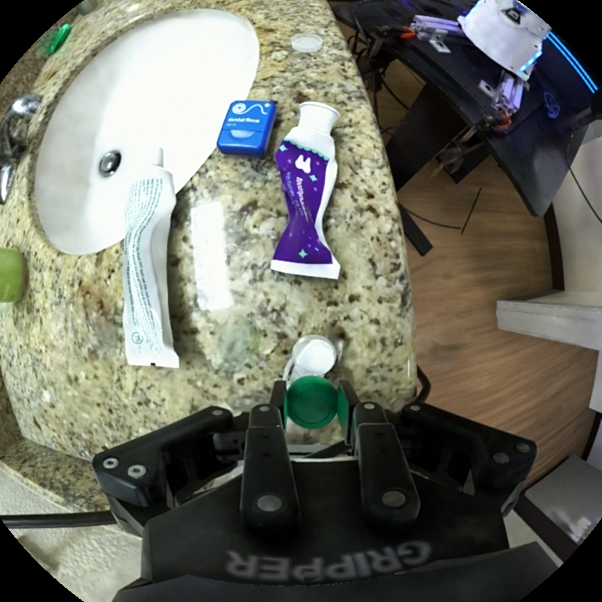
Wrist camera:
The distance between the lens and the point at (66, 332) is 0.181 m.
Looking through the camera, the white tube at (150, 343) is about 0.158 m away.
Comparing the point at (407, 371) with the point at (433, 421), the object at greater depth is the point at (407, 371).
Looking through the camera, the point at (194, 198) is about 0.179 m away.
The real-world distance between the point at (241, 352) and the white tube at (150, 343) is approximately 0.068 m.
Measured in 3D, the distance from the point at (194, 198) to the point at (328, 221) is 0.107 m.
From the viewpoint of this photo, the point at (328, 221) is 0.182 m away.
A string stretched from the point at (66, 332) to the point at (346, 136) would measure 0.323 m.
